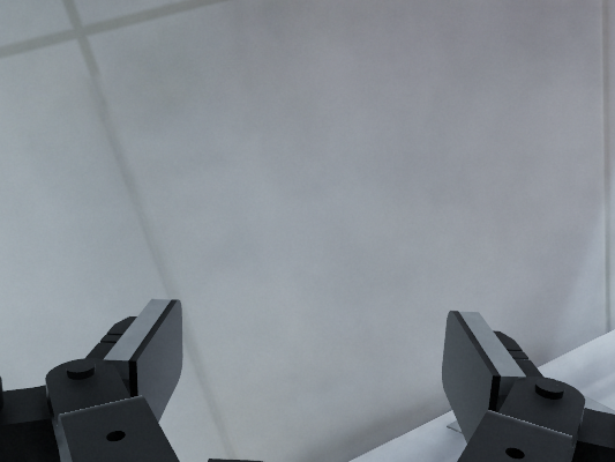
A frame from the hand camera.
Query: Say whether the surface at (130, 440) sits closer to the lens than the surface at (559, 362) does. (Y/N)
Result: Y
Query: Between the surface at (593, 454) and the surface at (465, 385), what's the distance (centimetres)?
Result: 3.4 cm
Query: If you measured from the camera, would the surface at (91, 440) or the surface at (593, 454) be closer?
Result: the surface at (91, 440)
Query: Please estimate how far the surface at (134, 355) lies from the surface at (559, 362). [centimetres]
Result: 35.4 cm
